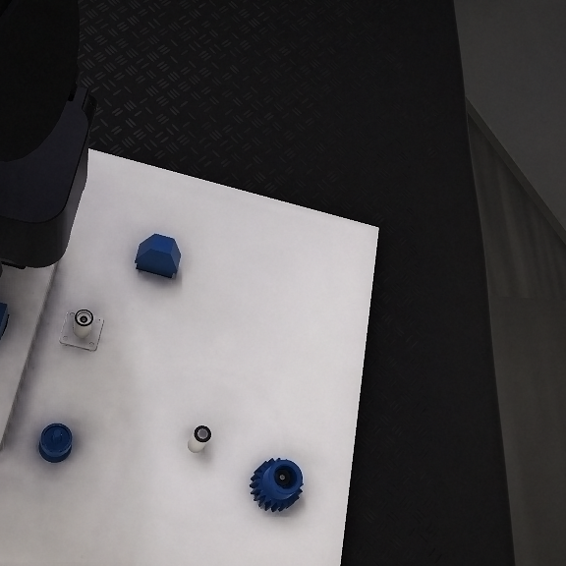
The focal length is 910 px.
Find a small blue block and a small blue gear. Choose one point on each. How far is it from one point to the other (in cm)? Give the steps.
Small blue block: at (165, 252), depth ≈ 42.9 cm
Small blue gear: at (277, 502), depth ≈ 40.5 cm
Offset in the image plane ≈ 12.4 cm
Depth offset = 42.9 - 40.5 = 2.4 cm
Distance = sqrt(offset in the image plane^2 + depth offset^2) = sqrt(12.4^2 + 2.4^2) = 12.6 cm
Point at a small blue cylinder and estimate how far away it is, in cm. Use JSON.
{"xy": [52, 445], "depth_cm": 39.1}
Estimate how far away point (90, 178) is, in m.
0.467
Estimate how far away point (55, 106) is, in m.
0.236
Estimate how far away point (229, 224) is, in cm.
47.4
